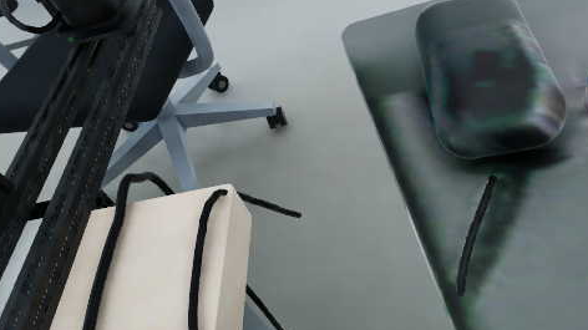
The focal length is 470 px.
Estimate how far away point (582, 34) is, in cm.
28.5
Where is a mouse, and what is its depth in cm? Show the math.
Pixel: (471, 81)
Endpoints: (426, 88), (546, 60)
Apparent size = sqrt((546 - 426)^2 + (88 - 60)^2) = 123 px
Actual size ≈ 5.9 cm
Distance = focal length * actual size / apparent size = 470 * 5.9 / 123 = 22.5 cm
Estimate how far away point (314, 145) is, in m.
1.50
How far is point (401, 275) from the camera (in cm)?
115.1
